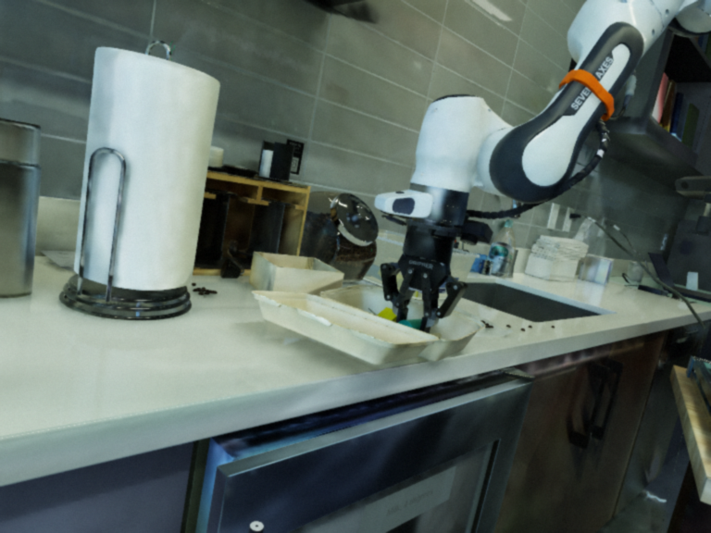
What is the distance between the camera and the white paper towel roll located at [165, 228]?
The white paper towel roll located at [165, 228] sits about 0.629 m away.
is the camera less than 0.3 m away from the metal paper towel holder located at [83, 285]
No
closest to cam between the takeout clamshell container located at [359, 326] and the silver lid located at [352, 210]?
I'd say the takeout clamshell container.
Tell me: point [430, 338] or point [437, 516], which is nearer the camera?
Point [430, 338], I think.
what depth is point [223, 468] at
Roughly 0.448 m from the viewpoint.
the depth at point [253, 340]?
It's about 0.640 m away.
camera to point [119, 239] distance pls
Close to 0.610 m.
